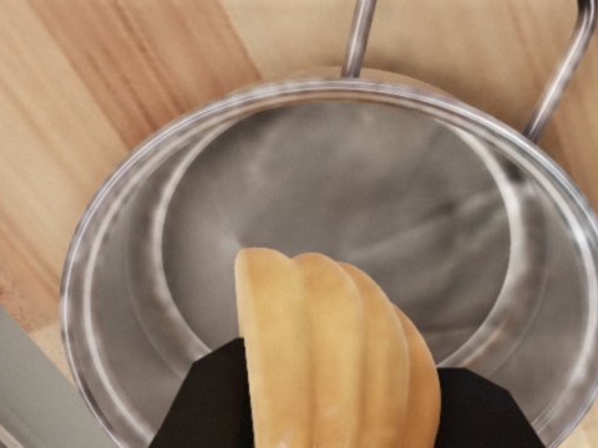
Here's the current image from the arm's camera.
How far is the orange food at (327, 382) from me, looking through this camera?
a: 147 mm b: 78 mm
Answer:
b
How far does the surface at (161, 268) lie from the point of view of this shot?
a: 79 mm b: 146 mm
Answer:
b
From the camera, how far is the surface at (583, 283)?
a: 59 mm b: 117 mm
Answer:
b
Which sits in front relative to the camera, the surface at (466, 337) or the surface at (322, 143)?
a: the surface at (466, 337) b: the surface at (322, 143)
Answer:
b
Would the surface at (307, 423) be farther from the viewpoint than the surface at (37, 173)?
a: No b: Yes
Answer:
a
